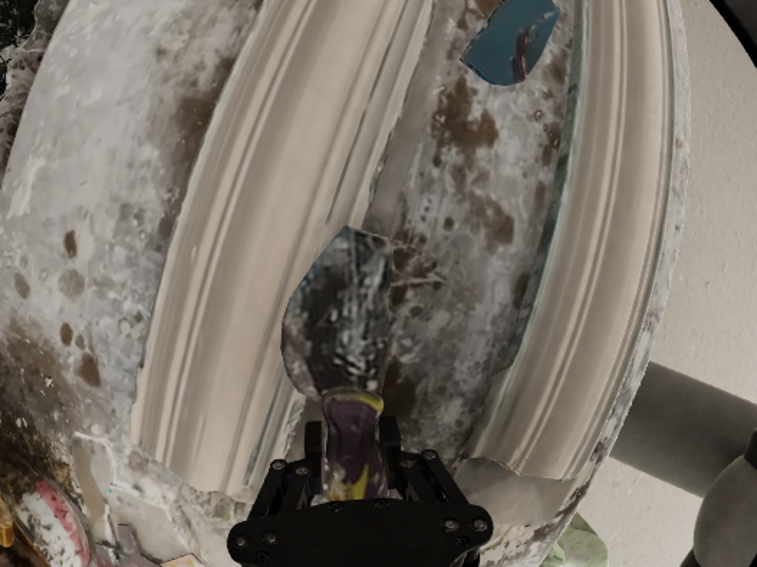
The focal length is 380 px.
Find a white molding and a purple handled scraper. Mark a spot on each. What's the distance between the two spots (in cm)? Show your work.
White molding: at (586, 244), depth ~ 19.6 cm
Purple handled scraper: at (344, 284), depth ~ 17.5 cm
Gap in the image plane ~ 15.4 cm
Depth gap = 19.6 - 17.5 = 2.1 cm
Total distance = sqrt(gap in the image plane**2 + depth gap**2) = sqrt(15.4**2 + 2.1**2) = 15.5 cm
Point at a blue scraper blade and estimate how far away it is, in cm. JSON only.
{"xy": [519, 33], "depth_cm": 19.8}
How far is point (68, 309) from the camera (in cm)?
23.6
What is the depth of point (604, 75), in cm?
18.5
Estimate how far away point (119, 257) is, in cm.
22.9
